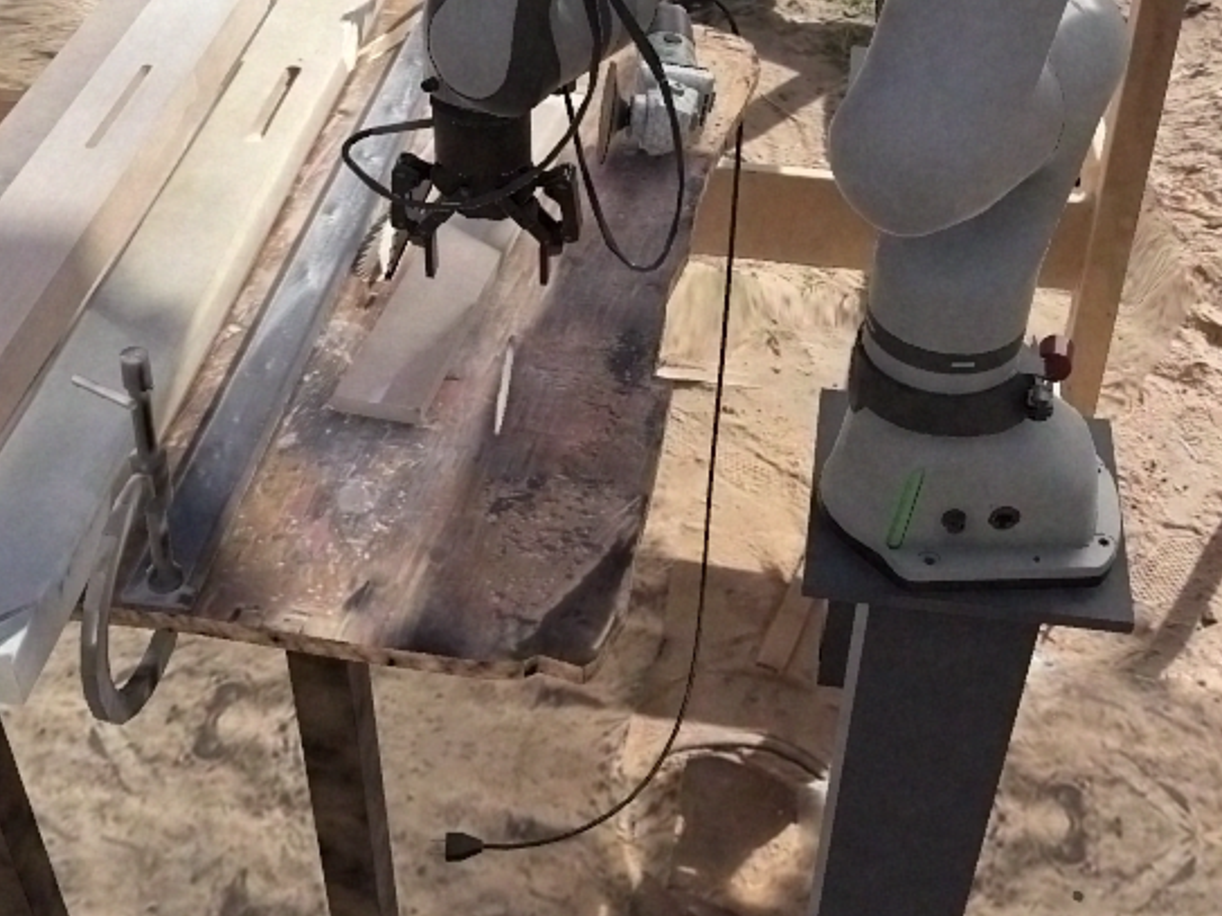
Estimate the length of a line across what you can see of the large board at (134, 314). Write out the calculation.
Physical size ≈ 9.6 cm
Edge pixels: (97, 291), (202, 356)
Size in the image = √((202 - 97)² + (356 - 291)²) = 123 px
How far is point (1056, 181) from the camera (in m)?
1.058
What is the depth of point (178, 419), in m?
1.277
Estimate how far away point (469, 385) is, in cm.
133.0
